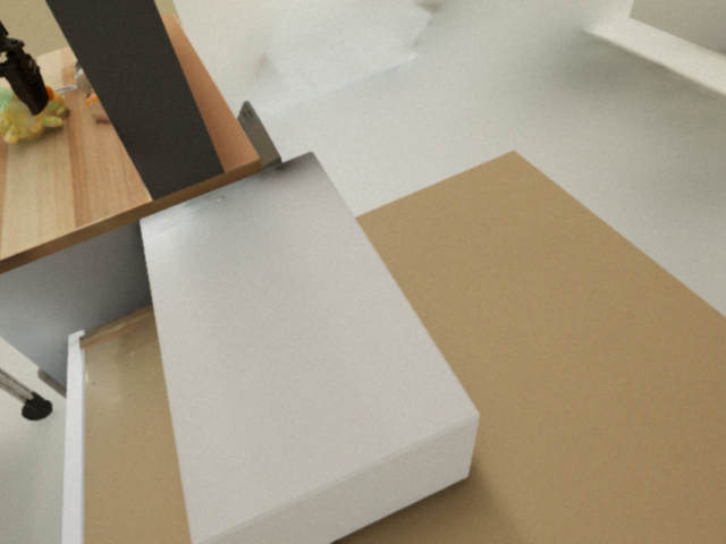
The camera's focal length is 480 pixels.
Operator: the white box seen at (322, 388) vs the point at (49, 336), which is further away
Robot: the point at (49, 336)
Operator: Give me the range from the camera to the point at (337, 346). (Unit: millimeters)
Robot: 296 mm
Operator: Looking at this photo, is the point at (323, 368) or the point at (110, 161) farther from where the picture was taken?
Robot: the point at (110, 161)
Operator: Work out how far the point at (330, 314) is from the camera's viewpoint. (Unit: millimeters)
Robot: 312 mm
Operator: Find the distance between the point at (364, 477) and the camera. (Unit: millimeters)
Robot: 255 mm
